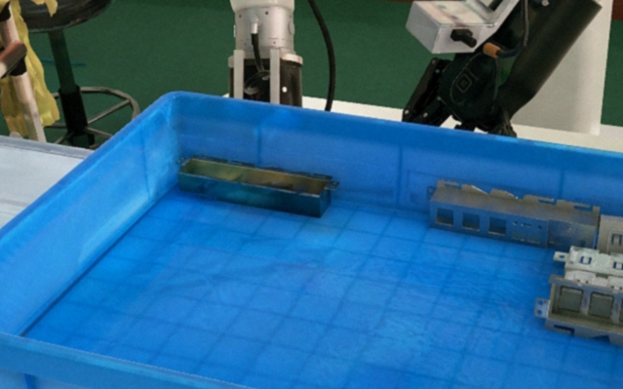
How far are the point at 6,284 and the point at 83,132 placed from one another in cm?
181.1

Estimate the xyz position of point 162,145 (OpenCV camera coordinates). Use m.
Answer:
(-0.122, -0.040, 0.896)

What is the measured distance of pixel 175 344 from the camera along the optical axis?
72.0 cm

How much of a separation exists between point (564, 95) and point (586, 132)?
8.7 cm

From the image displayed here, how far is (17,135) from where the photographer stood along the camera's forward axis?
1004 millimetres

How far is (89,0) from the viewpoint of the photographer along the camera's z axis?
2212 mm

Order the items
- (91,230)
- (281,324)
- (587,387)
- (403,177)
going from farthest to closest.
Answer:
(403,177)
(91,230)
(281,324)
(587,387)

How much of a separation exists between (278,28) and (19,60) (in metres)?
0.894

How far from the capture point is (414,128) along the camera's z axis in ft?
2.758

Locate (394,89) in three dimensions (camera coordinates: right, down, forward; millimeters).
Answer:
(217, -276, 2852)

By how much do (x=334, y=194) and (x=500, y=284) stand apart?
0.172m

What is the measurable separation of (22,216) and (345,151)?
0.267 meters

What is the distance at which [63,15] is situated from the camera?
2.184 m

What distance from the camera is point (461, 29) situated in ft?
2.870

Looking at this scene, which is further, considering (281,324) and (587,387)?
(281,324)

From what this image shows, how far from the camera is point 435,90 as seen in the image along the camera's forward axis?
1.008 metres

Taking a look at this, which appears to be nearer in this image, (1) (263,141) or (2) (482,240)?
(2) (482,240)

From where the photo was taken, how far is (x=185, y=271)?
31.41 inches

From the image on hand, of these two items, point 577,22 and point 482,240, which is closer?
point 482,240

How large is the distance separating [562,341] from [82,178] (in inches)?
13.89

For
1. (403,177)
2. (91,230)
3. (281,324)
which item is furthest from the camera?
(403,177)

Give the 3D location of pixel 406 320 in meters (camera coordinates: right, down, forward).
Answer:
(0.064, 0.085, 0.740)

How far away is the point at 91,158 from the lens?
31.45 inches
